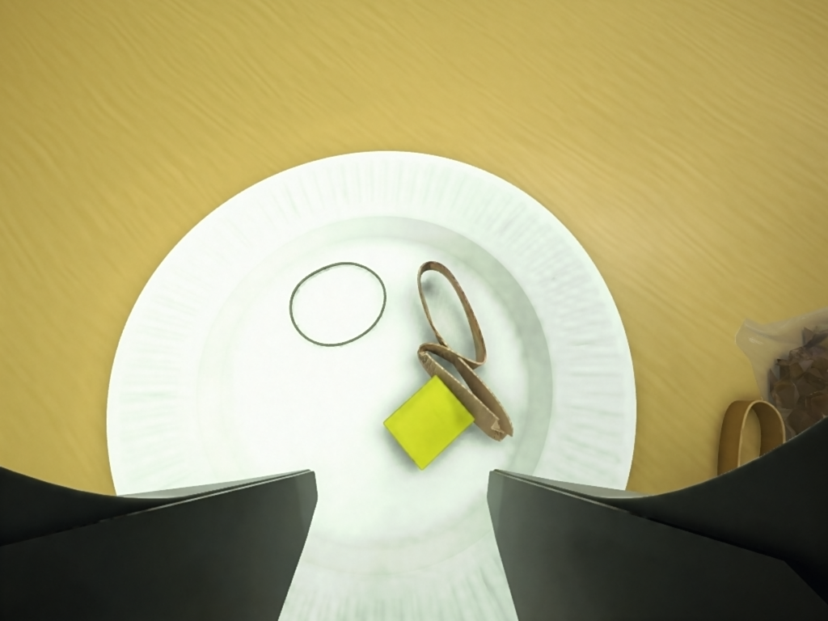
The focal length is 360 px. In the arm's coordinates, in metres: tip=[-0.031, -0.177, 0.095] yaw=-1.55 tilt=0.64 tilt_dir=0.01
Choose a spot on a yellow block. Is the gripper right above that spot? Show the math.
Yellow block: pixel (438, 427)
Spot straight below the gripper: (404, 456)
Offset right in the picture ≈ 0.015 m
Offset up in the picture ≈ 0.014 m
Picture right, in the arm's axes = (cos(yaw), sin(yaw)) = (cos(-1.55), sin(-1.55)) = (0.021, -1.000)
Picture up, in the arm's axes = (-sin(yaw), cos(yaw)) = (1.000, 0.021)
Move = offset right × picture right + offset up × picture up = 0.015 × (0.021, -1.000) + 0.014 × (1.000, 0.021) = (0.014, -0.015) m
New position = tip + move = (-0.031, -0.177) + (0.014, -0.015) = (-0.017, -0.192) m
Length of the move = √(0.014² + (-0.015)²) = 0.021 m
Lined up (within 0.02 m)? 0.021 ≥ 0.02, so no
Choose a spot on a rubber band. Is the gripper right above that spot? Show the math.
Rubber band: pixel (481, 407)
Spot straight below the gripper: (404, 456)
Offset right in the picture ≈ 0.033 m
Offset up in the picture ≈ 0.022 m
Picture right, in the arm's axes = (cos(yaw), sin(yaw)) = (cos(-1.55), sin(-1.55)) = (0.021, -1.000)
Picture up, in the arm's axes = (-sin(yaw), cos(yaw)) = (1.000, 0.021)
Move = offset right × picture right + offset up × picture up = 0.033 × (0.021, -1.000) + 0.022 × (1.000, 0.021) = (0.023, -0.033) m
New position = tip + move = (-0.031, -0.177) + (0.023, -0.033) = (-0.008, -0.210) m
Length of the move = √(0.023² + (-0.033)²) = 0.040 m
Lined up (within 0.02 m)? 0.040 ≥ 0.02, so no
